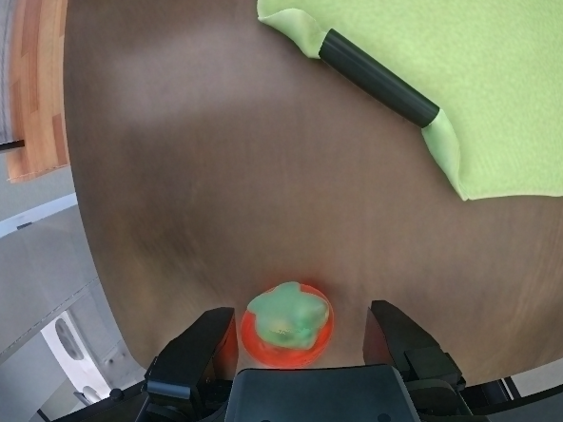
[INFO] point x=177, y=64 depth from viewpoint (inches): 4.2
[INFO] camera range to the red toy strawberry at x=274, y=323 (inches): 3.8
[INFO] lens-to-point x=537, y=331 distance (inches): 4.5
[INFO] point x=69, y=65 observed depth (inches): 4.5
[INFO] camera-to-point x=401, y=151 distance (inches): 4.0
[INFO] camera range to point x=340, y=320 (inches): 5.1
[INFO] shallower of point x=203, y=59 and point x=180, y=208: point x=203, y=59
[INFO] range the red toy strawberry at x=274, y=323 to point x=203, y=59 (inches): 4.4
